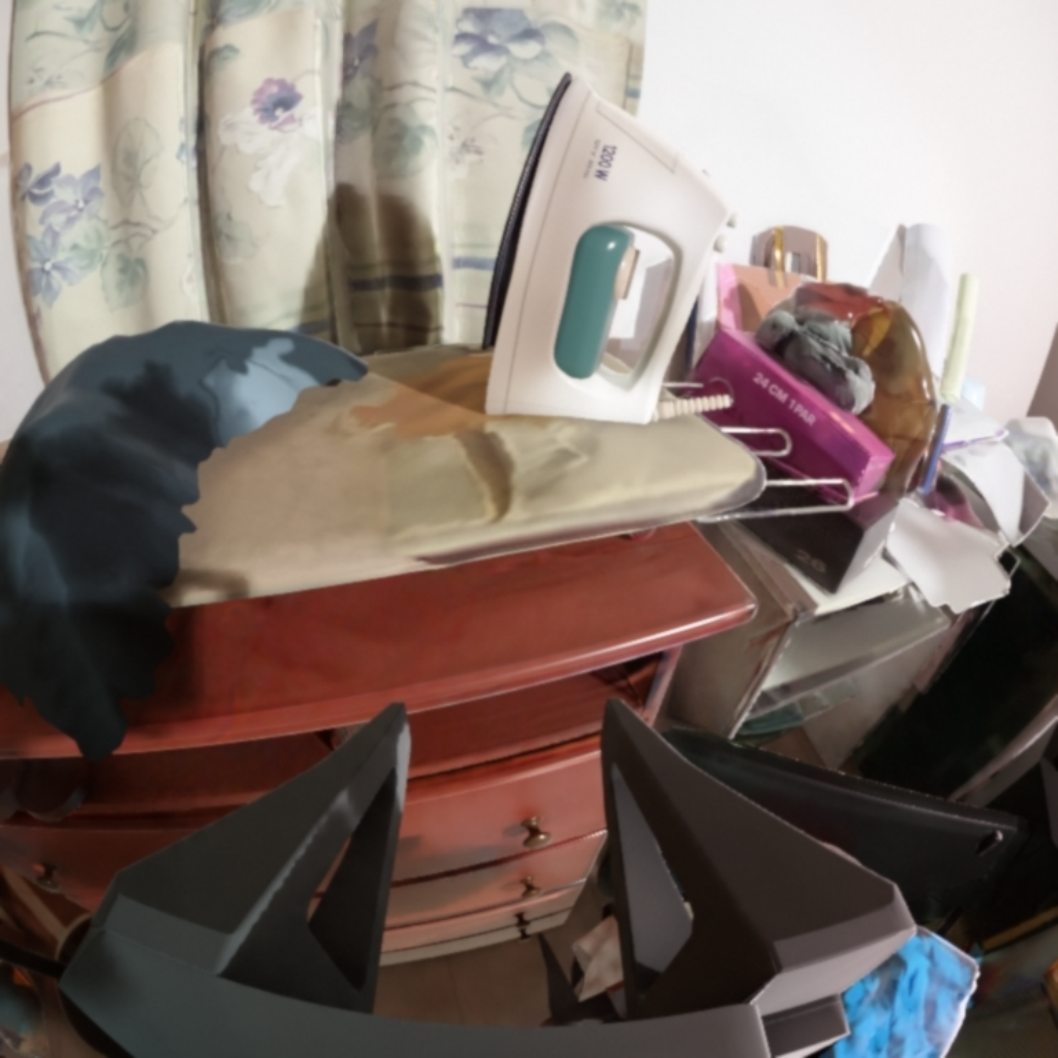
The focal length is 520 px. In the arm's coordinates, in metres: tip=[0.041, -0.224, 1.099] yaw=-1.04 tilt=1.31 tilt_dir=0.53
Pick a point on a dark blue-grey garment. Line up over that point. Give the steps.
Dark blue-grey garment: pixel (87, 444)
Going straight down, the gripper lands at: (512, 978)
Gap right in the picture ≈ -0.213 m
Gap up in the picture ≈ 0.115 m
Picture right, in the arm's axes = (cos(yaw), sin(yaw)) = (cos(-1.04), sin(-1.04)) = (0.506, -0.862)
Picture up, in the arm's axes = (-sin(yaw), cos(yaw)) = (0.862, 0.506)
Move = gap right * picture right + gap up * picture up = -0.213 * (0.506, -0.862) + 0.115 * (0.862, 0.506) = (-0.009, 0.242) m
Target = tip + move = (0.041, -0.224) + (-0.009, 0.242) = (0.032, 0.018) m
Distance to move = sqrt((-0.009)^2 + 0.242^2) = 0.242 m
Lined up before the move (within 0.02 m)? 0.242 >= 0.02, so no
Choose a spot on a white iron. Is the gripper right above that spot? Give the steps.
White iron: pixel (568, 256)
Going straight down, the gripper lands at: (512, 978)
Gap right in the picture ≈ 0.029 m
Gap up in the picture ≈ 0.274 m
Picture right, in the arm's axes = (cos(yaw), sin(yaw)) = (cos(-1.04), sin(-1.04)) = (0.506, -0.862)
Picture up, in the arm's axes = (-sin(yaw), cos(yaw)) = (0.862, 0.506)
Move = gap right * picture right + gap up * picture up = 0.029 * (0.506, -0.862) + 0.274 * (0.862, 0.506) = (0.251, 0.114) m
Target = tip + move = (0.041, -0.224) + (0.251, 0.114) = (0.292, -0.110) m
Distance to move = sqrt(0.251^2 + 0.114^2) = 0.276 m
Lined up (within 0.02 m)? 0.276 >= 0.02, so no
